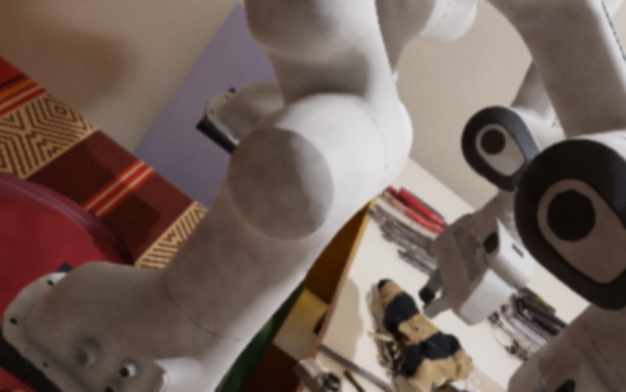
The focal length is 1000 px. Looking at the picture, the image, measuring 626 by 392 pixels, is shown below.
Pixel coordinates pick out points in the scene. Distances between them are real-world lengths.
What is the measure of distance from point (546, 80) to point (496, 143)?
19.52 inches

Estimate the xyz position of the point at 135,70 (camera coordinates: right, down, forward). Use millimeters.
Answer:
(-352, -249, 2059)

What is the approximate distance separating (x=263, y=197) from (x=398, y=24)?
0.669 meters

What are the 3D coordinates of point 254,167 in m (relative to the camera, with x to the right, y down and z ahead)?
(-0.045, -0.022, 0.789)

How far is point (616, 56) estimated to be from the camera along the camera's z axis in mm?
711

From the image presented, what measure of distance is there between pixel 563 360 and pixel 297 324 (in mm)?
1424

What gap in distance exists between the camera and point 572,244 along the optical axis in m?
0.606

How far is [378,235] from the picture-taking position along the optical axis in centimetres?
164.0

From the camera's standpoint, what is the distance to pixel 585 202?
0.601 m

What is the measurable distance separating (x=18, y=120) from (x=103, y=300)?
1014 mm

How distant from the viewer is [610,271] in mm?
595

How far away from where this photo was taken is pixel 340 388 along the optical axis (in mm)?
1212

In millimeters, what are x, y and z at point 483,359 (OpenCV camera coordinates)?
(266, 256, 1544)

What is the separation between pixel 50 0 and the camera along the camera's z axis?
2039mm

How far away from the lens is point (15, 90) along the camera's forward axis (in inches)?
77.34

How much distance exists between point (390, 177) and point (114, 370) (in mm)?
322

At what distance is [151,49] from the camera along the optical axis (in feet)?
6.670
